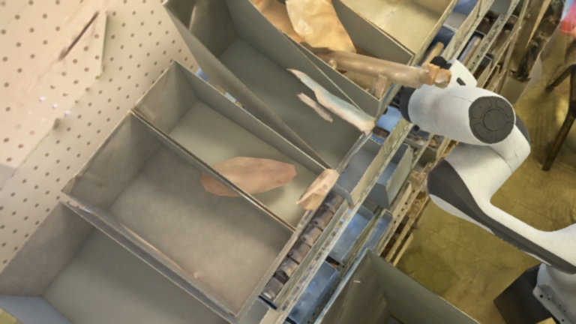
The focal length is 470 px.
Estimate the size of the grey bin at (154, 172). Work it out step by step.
Real span: about 32.6 cm
Edge pixels: (95, 150), (271, 276)
Span in pixels = sqrt((271 - 95)^2 + (276 - 150)^2) = 216 px
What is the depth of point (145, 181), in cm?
79.5
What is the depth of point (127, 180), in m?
0.79
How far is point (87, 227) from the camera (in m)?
0.75
